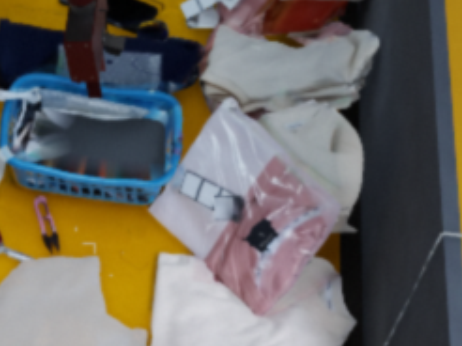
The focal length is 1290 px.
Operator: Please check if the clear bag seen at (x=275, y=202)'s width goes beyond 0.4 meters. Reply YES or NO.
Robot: NO
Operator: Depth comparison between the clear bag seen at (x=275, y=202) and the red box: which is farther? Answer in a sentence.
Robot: Between the clear bag seen at (x=275, y=202) and the red box, the one lying at greater depth is the red box.
